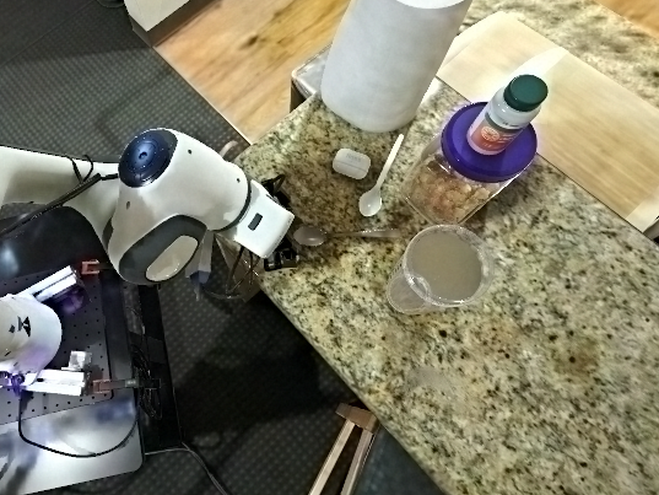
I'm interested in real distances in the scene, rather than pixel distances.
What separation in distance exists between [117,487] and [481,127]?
157.6cm

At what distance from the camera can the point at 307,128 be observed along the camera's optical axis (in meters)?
0.822

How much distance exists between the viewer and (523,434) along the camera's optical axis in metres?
0.720

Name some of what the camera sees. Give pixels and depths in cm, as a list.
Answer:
- clear jar (444, 197): 70.2 cm
- pill bottle (491, 134): 59.9 cm
- clear container (421, 272): 75.1 cm

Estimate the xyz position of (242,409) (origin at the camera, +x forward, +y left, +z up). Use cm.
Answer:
(157.5, 32.7, -56.6)

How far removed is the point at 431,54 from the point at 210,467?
1.435 m

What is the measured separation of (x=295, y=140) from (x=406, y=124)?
198 millimetres

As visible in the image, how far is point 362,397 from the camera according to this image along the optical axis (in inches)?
27.91

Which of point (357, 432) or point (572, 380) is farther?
point (357, 432)

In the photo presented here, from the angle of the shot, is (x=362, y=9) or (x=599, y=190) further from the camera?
(x=599, y=190)

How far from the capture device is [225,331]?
1.642m

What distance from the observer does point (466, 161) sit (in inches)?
25.03

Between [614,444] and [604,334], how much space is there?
14.8 cm

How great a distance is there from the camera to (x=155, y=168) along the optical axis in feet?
1.345

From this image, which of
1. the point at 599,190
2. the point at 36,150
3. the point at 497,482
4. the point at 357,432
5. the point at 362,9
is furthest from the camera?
the point at 357,432

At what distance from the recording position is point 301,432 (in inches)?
62.31

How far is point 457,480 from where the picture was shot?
2.265 feet

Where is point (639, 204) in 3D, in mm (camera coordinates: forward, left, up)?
(947, -521, 81)
